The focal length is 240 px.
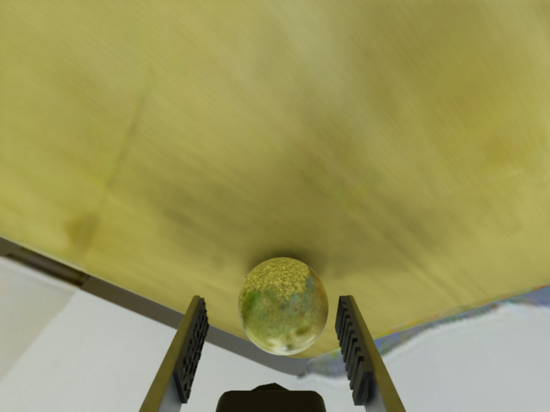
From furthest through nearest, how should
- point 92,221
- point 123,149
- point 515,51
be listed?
point 92,221
point 123,149
point 515,51

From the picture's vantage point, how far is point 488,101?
8.6 cm

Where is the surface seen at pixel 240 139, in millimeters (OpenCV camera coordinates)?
(-15, -28, 104)

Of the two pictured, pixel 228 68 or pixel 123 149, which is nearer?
pixel 228 68

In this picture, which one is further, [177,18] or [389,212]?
[389,212]

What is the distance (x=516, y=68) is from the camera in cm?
7.9

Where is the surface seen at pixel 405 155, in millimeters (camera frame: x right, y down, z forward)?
(55, -21, 102)

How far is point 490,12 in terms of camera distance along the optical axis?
0.233ft

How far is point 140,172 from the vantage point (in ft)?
0.391

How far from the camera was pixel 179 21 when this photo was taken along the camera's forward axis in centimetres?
7.9

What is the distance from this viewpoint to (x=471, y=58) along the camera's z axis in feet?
0.258

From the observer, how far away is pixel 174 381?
0.311 feet

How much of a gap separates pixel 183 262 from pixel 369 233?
0.396 ft

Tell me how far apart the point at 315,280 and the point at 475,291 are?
11.3 centimetres

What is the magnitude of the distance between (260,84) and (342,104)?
32mm

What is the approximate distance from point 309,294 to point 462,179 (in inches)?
3.40

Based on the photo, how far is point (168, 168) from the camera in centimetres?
11.6
